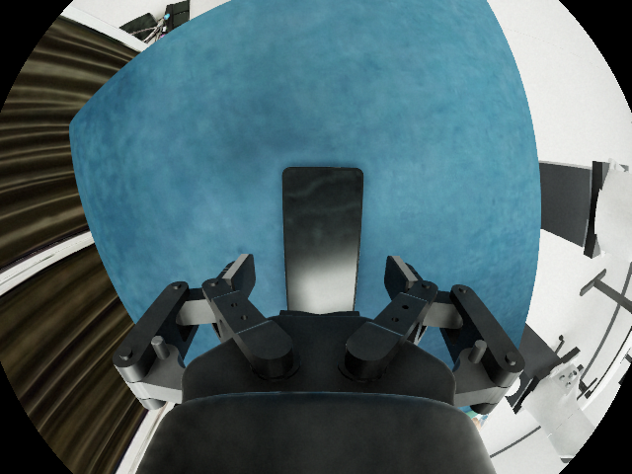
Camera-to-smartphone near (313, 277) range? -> 22.6 cm.
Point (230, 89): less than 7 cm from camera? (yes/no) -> No.
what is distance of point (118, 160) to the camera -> 19.8 cm.
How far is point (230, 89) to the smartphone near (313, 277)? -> 20.1 cm.
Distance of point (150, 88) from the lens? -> 17.4 cm.
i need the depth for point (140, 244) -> 23.0 cm.
